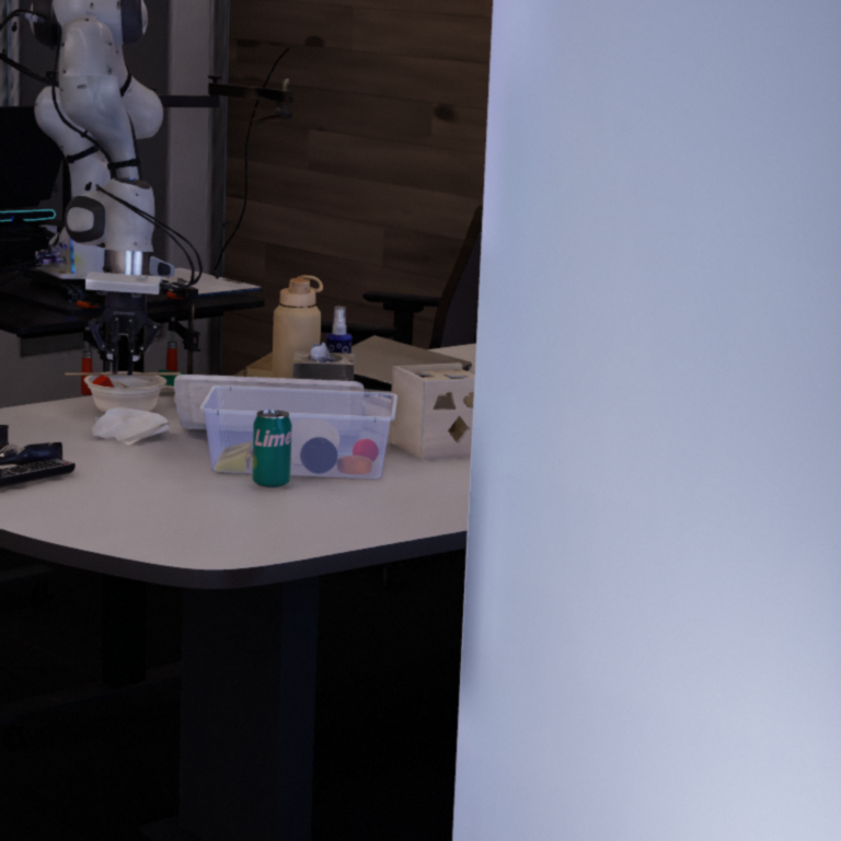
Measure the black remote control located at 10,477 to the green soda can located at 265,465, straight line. 0.41 m
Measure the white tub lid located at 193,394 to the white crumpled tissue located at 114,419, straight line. 0.16 m
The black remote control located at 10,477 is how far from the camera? 3.39 m
